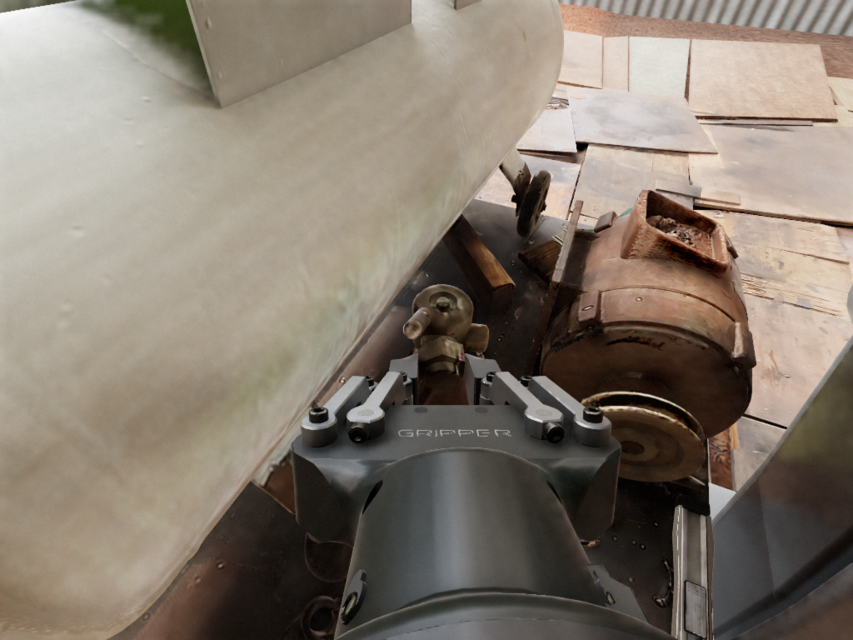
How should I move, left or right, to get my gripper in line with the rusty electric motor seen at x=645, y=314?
right
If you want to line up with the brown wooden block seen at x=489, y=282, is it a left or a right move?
right
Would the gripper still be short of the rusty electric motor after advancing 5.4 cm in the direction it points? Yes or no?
yes
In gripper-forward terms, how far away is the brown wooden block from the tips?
33.7 cm
